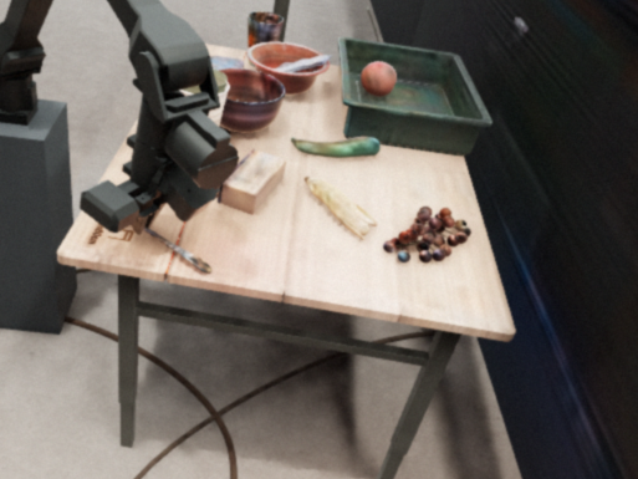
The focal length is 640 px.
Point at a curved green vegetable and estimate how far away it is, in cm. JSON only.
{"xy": [347, 146], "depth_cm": 107.6}
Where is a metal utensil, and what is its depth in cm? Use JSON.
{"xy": [190, 259], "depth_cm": 81.5}
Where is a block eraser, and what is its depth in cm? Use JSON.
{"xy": [265, 179], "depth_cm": 94.0}
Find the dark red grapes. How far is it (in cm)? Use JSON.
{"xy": [409, 237], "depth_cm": 87.5}
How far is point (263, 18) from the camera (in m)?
1.35
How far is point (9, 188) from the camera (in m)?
1.08
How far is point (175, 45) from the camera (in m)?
0.66
